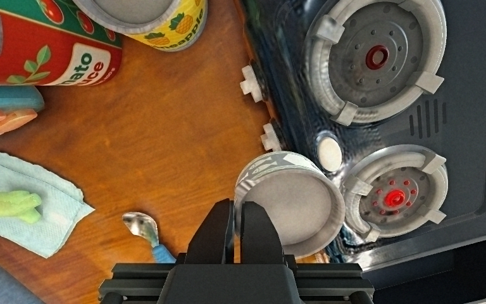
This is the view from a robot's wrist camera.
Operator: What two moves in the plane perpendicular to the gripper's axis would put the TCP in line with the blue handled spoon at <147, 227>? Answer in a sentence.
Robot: The horizontal and vertical correction to target the blue handled spoon at <147, 227> is 4.3 inches left and 3.2 inches down.
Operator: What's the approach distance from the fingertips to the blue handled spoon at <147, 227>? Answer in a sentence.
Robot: Along the gripper's pointing direction, the blue handled spoon at <147, 227> lies ahead of the fingertips by 2.9 inches.
